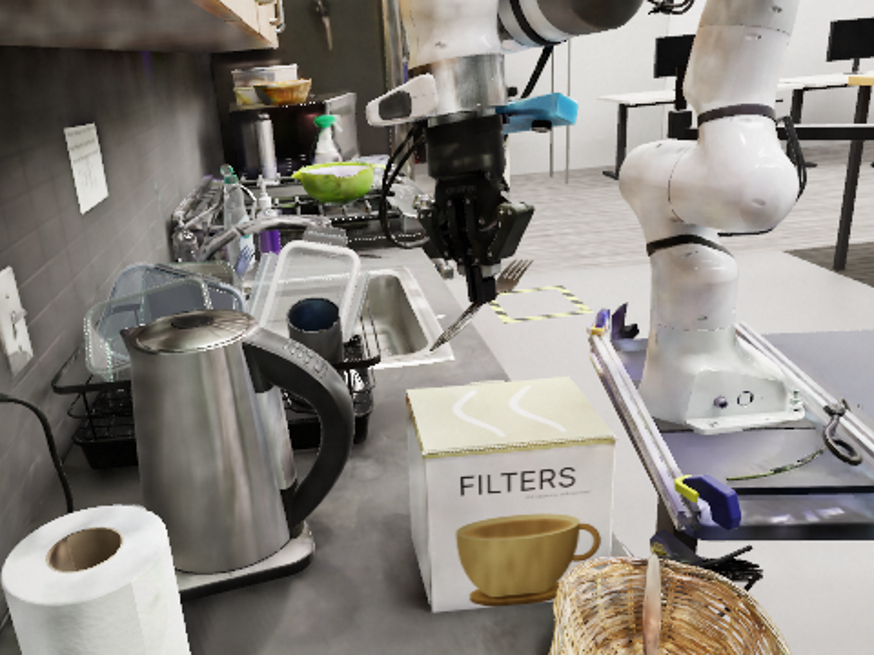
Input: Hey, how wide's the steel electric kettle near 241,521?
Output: approx. 20.4 cm
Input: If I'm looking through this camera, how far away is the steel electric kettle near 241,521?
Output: approx. 69.5 cm
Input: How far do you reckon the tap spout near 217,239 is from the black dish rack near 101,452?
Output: approx. 54.1 cm
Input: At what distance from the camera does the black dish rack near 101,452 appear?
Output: approx. 92.6 cm
